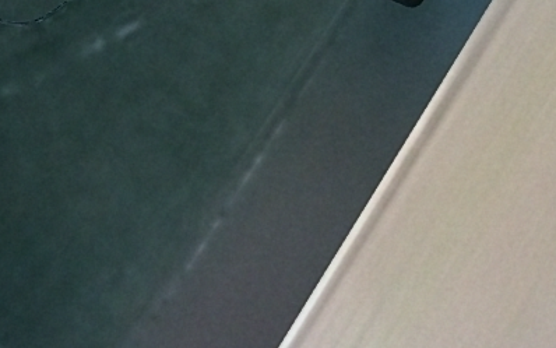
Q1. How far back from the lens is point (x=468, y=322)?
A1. Depth: 11.3 in.

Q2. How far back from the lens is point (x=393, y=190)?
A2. Depth: 12.1 in.

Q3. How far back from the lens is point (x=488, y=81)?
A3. Depth: 12.2 in.

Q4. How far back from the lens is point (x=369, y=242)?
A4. Depth: 12.0 in.

